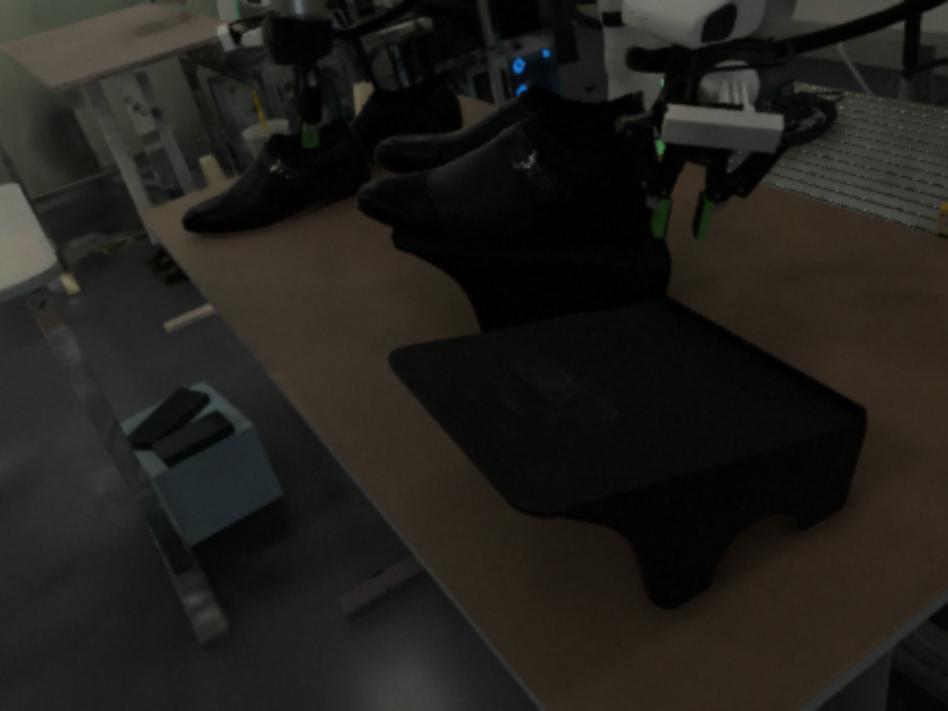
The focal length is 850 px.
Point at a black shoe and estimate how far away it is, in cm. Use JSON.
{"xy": [285, 170], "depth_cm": 116.1}
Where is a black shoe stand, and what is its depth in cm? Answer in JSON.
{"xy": [664, 433], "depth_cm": 51.6}
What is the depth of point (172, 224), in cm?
126.6
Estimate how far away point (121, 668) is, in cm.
172.9
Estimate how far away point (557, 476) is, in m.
0.470
